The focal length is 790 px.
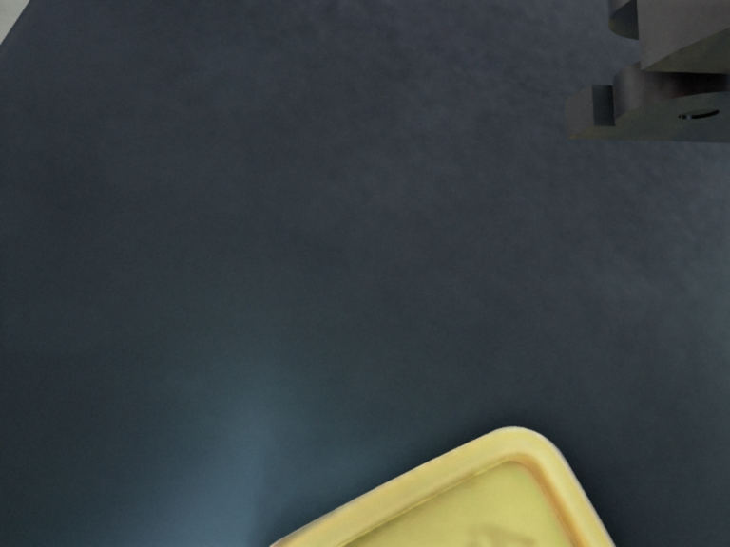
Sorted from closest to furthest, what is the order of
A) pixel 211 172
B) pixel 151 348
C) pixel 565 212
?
pixel 151 348
pixel 211 172
pixel 565 212

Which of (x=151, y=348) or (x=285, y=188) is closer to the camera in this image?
(x=151, y=348)

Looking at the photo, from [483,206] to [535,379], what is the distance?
0.05m

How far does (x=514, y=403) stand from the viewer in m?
0.18

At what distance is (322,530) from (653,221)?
0.13 m

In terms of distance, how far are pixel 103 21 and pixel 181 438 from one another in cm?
10.4

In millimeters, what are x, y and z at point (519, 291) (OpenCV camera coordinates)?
(38, 4, 195)

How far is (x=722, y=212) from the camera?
0.23m

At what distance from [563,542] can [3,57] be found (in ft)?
0.54

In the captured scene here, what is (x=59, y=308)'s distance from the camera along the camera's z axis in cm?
15.9

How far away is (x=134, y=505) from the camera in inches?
5.80

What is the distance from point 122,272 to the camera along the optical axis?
16.6 centimetres

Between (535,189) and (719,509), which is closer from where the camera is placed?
(719,509)

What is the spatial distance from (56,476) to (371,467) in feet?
0.20

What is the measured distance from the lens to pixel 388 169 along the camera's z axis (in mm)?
199

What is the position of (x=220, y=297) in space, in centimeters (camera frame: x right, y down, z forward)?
(-3.1, 0.5, 17.0)

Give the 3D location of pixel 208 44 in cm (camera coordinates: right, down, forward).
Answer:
(-3.9, -5.8, 19.8)

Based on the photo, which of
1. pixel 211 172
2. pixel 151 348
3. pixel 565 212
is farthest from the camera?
pixel 565 212

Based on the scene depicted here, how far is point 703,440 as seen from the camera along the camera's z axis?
0.19m

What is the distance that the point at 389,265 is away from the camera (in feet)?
0.61

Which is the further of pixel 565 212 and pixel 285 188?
pixel 565 212

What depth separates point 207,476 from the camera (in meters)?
0.15

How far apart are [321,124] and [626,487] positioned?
11.3 cm
